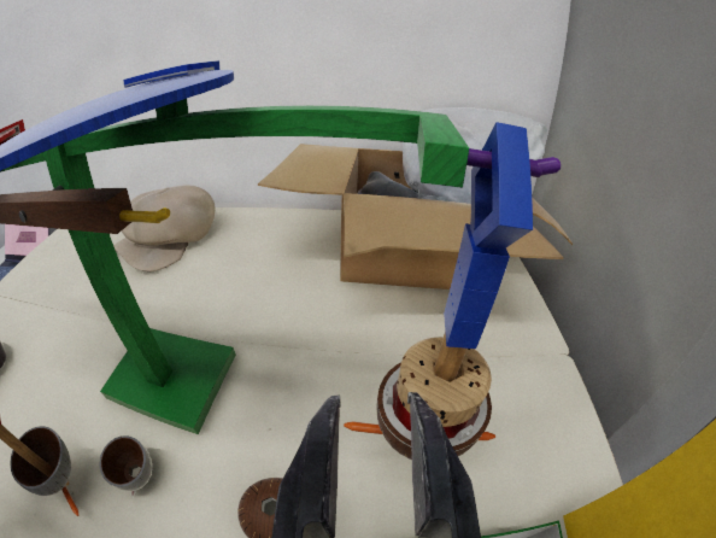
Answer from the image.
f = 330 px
The red-handled rod seen at (39,463) — depth? (in meters) A rough figure will do. Format: JSON
=> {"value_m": 0.17}
In this picture, how far from the camera is the small grey bowl seen at (119,461)? (in meters) A rough figure will do. Format: JSON
=> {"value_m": 0.24}
distance camera the blue rod seen at (464,323)
(in meters) A rough figure will do. Format: JSON
=> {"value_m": 0.13}
How far from the camera would you say the stand seen at (193,368) is? (in meters) A rough figure will do. Format: JSON
=> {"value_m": 0.35}
What's the depth to pixel (328,6)? (in meters) A rough figure will do. Format: JSON
=> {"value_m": 0.50}
